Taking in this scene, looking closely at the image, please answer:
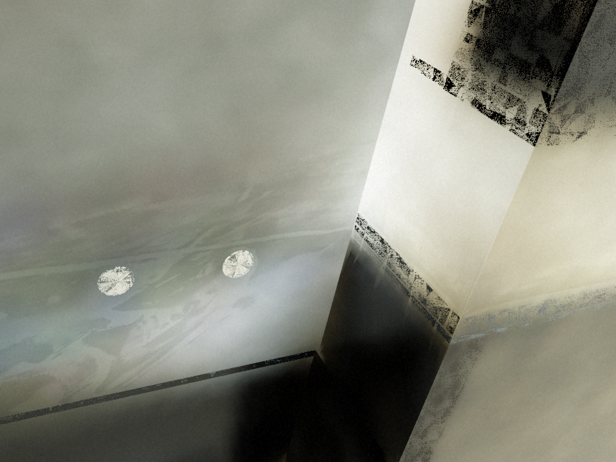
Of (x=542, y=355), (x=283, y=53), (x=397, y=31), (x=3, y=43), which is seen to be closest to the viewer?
(x=3, y=43)

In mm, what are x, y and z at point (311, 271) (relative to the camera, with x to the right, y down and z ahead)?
(4, 66, 1012)

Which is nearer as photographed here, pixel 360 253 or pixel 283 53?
pixel 283 53

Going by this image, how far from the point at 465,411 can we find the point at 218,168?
527mm

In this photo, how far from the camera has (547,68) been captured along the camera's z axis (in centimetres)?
65.1

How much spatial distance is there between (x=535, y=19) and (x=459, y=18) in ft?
0.37

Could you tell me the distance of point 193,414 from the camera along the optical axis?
1082 millimetres

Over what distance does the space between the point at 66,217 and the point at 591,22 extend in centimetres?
61.3

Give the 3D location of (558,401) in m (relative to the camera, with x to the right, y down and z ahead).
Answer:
(0.429, 0.294, 1.099)

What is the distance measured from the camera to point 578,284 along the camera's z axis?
0.89 meters

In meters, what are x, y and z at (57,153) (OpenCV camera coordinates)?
(-0.290, -0.089, 0.700)

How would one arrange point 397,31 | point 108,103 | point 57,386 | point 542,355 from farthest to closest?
point 542,355, point 57,386, point 397,31, point 108,103

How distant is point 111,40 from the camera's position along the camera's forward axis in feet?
2.16

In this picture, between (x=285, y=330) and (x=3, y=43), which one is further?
(x=285, y=330)

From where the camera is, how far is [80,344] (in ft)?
2.87

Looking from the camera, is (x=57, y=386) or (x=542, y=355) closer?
(x=57, y=386)

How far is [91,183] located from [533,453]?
0.94m

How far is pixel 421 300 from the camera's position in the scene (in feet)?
2.85

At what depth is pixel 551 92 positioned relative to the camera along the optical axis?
25.59 inches

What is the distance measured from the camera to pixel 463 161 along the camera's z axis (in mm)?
769

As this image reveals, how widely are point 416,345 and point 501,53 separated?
0.41m

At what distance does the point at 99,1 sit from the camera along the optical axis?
63.1 cm

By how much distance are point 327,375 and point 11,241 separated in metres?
0.59
